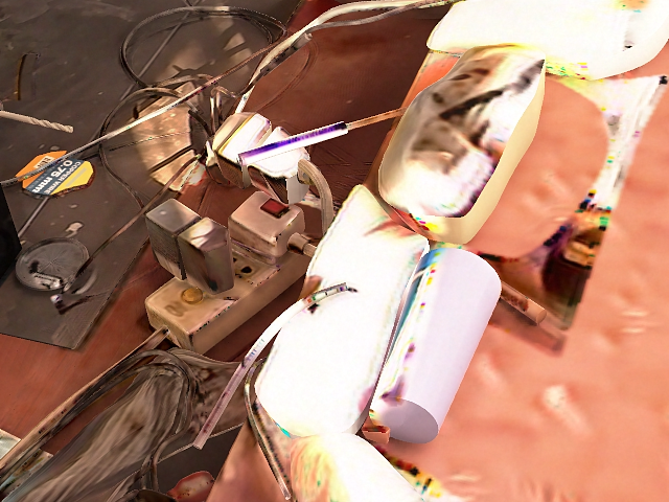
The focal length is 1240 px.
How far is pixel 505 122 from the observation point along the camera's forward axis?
650 mm

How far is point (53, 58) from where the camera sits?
1159mm

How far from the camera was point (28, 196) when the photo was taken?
101.3 centimetres

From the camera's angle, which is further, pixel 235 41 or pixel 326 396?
pixel 235 41

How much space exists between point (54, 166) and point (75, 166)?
0.018m

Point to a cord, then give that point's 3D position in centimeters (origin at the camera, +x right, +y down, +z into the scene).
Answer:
(176, 10), at (-15.0, -22.8, 117.5)

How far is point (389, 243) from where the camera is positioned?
62.6cm

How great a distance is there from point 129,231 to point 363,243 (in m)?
0.385

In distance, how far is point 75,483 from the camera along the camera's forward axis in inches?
29.33

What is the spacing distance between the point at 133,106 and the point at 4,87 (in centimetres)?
13.0

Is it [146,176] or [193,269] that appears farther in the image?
[146,176]

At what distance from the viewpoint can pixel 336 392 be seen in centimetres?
55.6

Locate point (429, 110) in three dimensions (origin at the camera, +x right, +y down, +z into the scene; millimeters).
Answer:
(51, -76, 669)

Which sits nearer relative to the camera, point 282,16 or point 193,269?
point 193,269

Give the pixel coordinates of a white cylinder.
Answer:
[461,283]

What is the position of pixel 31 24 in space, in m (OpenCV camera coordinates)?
(-0.294, -0.220, 1.205)

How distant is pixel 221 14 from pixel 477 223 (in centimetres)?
62.1

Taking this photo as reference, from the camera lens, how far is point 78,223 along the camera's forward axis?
0.983m

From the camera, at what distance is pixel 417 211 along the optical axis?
2.065 ft
